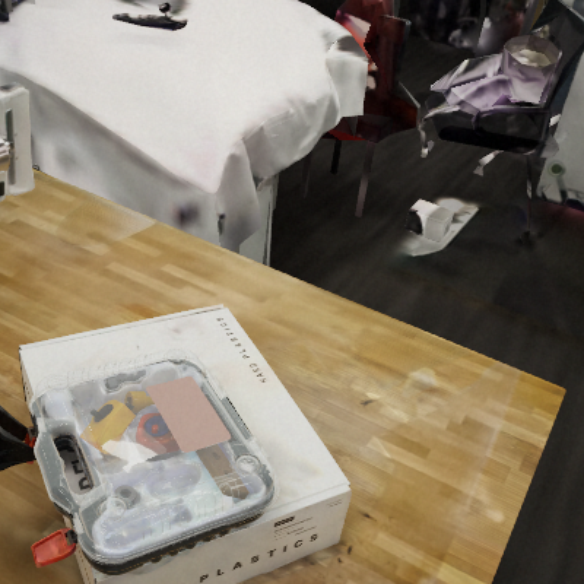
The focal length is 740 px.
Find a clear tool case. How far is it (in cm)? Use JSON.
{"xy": [146, 457], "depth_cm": 84.1}
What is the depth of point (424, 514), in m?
1.067
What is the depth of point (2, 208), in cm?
159.2
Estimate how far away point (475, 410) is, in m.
1.260
